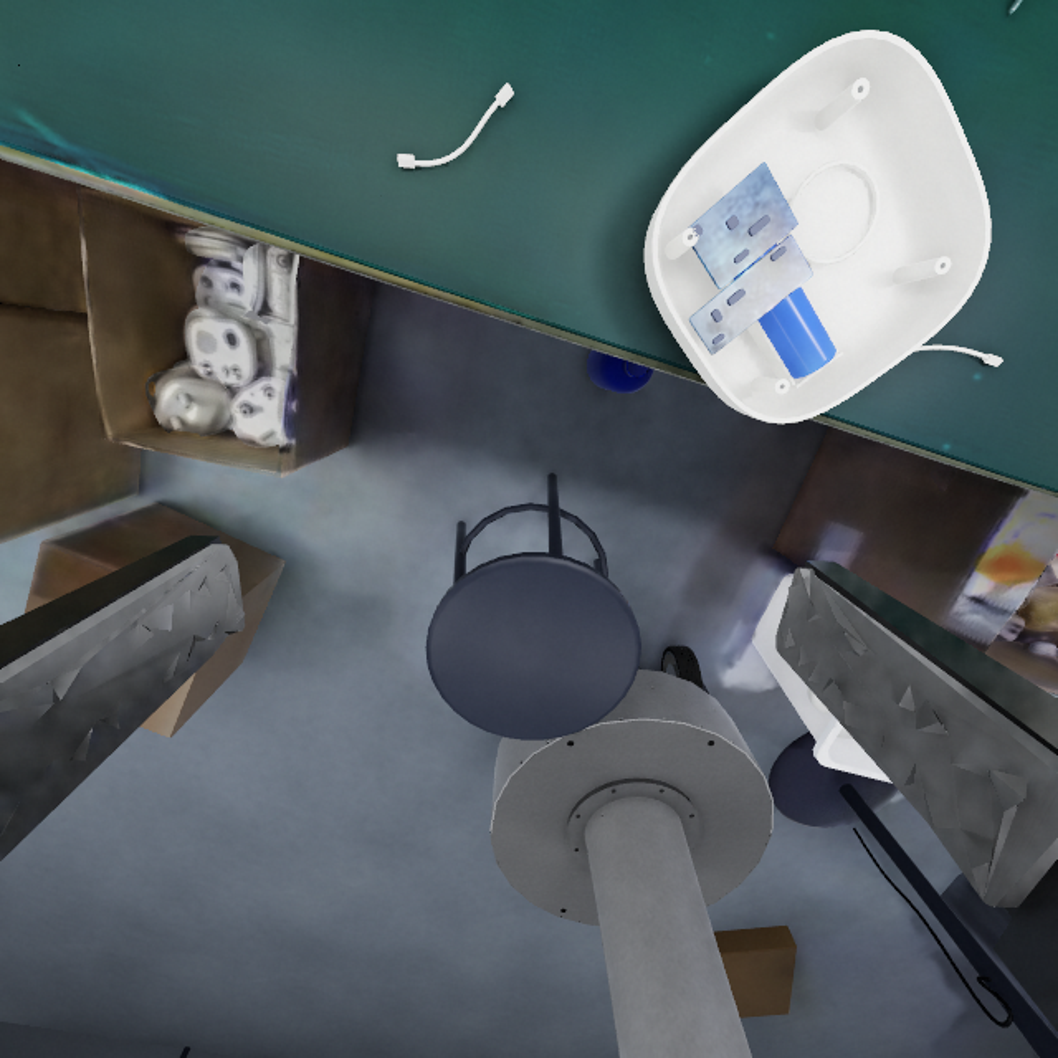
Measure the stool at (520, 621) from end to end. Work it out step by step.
Physical size: about 38.3 cm
Endpoints: (472, 529), (578, 730)
Apparent size = sqrt((578 - 472)^2 + (730 - 529)^2) = 227 px
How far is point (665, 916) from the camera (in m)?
0.670
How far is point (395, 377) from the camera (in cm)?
93.2
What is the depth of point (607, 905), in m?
0.724
